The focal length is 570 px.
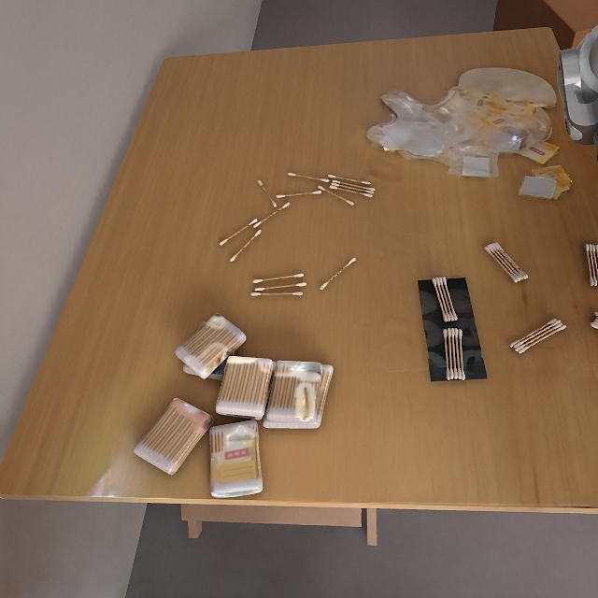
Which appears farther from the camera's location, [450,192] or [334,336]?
[450,192]

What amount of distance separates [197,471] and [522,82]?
0.812 meters

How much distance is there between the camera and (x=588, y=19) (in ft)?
4.221

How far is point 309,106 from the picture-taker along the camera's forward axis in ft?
3.281

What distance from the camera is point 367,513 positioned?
3.287 ft

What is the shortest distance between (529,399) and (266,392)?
28.6 cm

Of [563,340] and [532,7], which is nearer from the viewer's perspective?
[563,340]

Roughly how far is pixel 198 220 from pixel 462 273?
391mm

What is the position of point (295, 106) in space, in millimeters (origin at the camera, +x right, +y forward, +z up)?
(-6, 1007, 343)

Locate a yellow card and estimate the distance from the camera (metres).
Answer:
[531, 152], 0.855 metres

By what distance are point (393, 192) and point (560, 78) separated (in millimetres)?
293

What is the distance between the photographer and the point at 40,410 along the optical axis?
2.224 ft

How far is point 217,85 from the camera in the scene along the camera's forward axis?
1.079m

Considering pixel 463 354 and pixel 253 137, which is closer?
pixel 463 354

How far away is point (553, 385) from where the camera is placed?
0.622m

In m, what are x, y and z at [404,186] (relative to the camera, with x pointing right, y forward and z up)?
(0.157, 0.846, 0.168)

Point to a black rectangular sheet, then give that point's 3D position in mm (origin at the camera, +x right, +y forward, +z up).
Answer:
(431, 328), at (159, 683, -35)

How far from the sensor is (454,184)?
836mm

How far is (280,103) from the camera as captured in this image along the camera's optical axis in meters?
1.018
